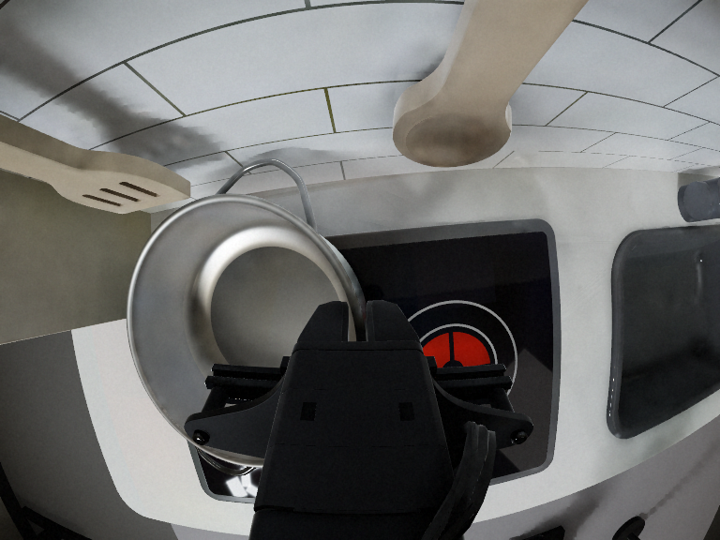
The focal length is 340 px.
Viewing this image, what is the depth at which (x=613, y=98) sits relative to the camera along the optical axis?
0.096 metres

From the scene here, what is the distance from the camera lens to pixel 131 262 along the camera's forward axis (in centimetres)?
18.3

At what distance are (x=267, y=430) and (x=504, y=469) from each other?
207 millimetres

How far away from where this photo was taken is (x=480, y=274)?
0.201 metres

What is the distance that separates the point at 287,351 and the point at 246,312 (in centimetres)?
3.2

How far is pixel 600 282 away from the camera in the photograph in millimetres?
203

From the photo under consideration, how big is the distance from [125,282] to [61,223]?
0.202 feet

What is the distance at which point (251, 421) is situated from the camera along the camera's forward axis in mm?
77

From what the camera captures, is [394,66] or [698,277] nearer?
[394,66]

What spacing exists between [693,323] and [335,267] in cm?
44.2

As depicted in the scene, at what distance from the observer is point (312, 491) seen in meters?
0.037

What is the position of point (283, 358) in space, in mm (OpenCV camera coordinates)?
(-24, 28, 103)

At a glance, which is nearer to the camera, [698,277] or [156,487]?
[156,487]

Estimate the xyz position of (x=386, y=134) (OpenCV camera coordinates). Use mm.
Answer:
(12, -60, 139)

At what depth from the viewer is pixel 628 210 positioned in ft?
0.663

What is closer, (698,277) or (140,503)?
(140,503)

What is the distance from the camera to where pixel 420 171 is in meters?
0.202
